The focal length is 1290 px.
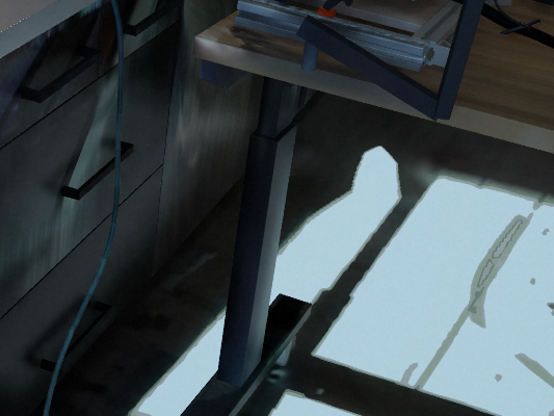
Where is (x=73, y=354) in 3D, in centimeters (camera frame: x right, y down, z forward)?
(-36.7, 26.3, 231.3)

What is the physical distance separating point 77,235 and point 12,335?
0.243 metres

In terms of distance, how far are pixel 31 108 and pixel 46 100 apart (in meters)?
0.049

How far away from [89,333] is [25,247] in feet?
1.130

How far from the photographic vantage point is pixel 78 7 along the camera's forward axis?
6.593ft

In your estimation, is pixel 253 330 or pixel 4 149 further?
pixel 253 330

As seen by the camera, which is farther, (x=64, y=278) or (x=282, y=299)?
(x=282, y=299)

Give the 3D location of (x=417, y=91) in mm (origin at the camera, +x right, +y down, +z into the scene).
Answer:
(186, -155, 1711)

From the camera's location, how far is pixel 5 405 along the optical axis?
216.7 cm

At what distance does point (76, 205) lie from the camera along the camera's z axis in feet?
7.348

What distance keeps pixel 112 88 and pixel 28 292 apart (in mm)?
392

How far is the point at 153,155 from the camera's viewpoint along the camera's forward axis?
2566 millimetres

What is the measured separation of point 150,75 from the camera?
2428 millimetres

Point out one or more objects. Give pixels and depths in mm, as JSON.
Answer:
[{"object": "drawer", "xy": [62, 171], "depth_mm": 2142}]

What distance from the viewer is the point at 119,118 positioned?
6.896 ft

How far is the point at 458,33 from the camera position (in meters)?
1.584

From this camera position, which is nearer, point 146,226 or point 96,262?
point 96,262

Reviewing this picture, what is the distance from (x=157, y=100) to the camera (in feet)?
8.216
